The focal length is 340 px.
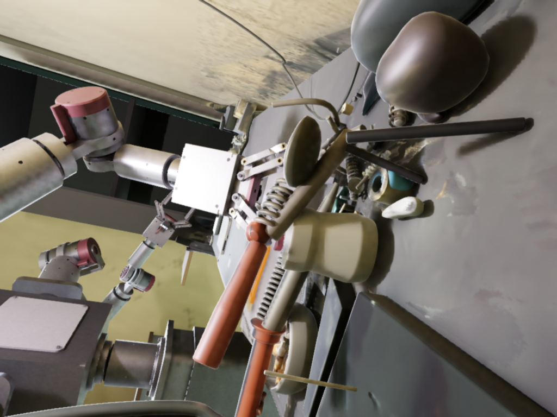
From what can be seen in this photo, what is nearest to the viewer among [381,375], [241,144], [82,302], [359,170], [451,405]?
[451,405]

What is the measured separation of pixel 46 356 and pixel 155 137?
128.6cm

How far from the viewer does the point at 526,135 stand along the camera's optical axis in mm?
209

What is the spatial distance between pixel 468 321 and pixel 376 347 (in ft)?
0.22

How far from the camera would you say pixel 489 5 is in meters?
0.26

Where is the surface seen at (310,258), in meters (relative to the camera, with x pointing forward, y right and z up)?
(0.301, 0.028, -0.043)

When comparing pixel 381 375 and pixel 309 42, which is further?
pixel 309 42

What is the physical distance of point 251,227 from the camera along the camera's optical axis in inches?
11.81

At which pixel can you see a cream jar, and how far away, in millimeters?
(331, 235), 301 millimeters

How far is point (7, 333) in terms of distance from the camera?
2.291 feet

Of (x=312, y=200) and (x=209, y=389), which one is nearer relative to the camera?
(x=312, y=200)

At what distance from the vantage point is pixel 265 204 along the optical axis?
0.30m

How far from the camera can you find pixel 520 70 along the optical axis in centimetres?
22.3

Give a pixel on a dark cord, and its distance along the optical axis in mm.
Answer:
(205, 2), 556 mm

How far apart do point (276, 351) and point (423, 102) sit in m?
0.34

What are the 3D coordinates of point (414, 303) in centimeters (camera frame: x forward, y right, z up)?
(26.5, 10.5, -7.3)

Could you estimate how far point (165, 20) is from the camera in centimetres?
69.4

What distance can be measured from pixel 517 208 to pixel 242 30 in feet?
1.96

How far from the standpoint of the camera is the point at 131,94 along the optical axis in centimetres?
171.9
